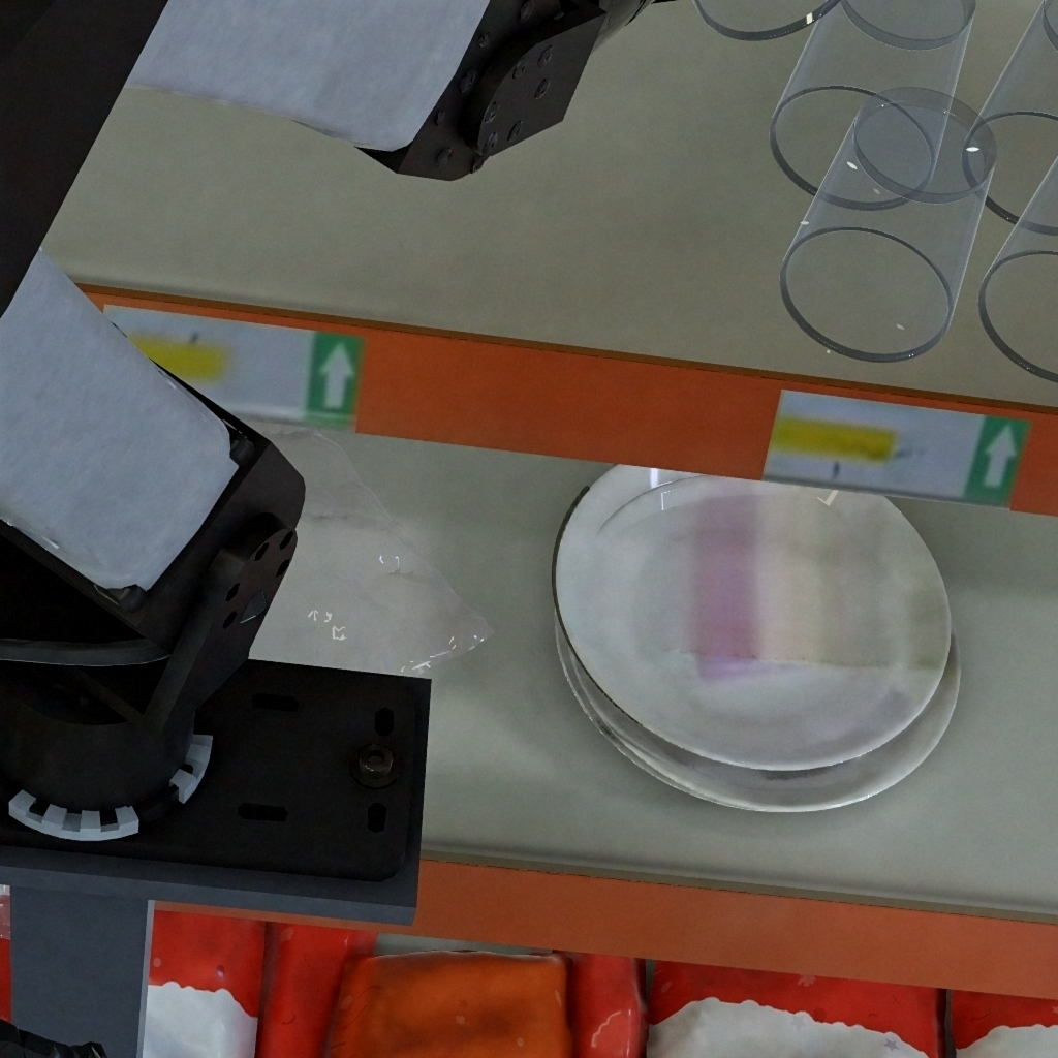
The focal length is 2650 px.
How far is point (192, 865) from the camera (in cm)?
81.0
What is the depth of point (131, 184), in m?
0.98
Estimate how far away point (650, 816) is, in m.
1.30
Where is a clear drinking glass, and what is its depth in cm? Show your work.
Pixel: (878, 279)
Opposite edges: (838, 353), (957, 100)
Apparent span = sqrt((957 - 838)^2 + (353 - 100)^2) = 280 px
True span ≈ 10.2 cm
Depth = focal length * true span / apparent span = 2650 * 10.2 / 280 = 96.5 cm
